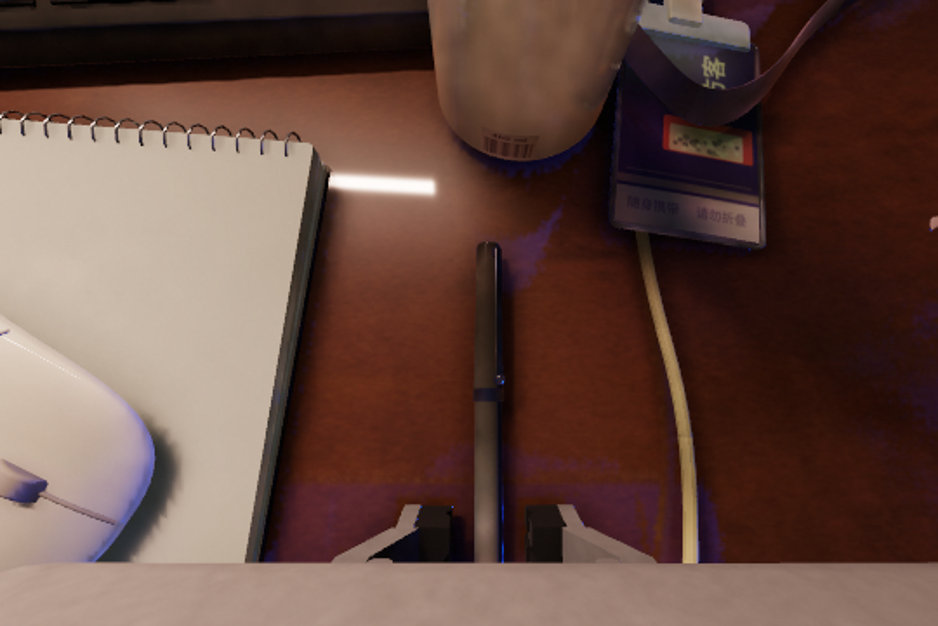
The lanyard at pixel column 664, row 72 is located 16.7 centimeters from the end effector's fingertips.
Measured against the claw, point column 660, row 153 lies right.
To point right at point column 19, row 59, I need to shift 18.7 centimeters left and 17.0 centimeters up.
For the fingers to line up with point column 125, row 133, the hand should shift 12.8 centimeters left.
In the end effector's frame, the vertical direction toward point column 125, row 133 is up.
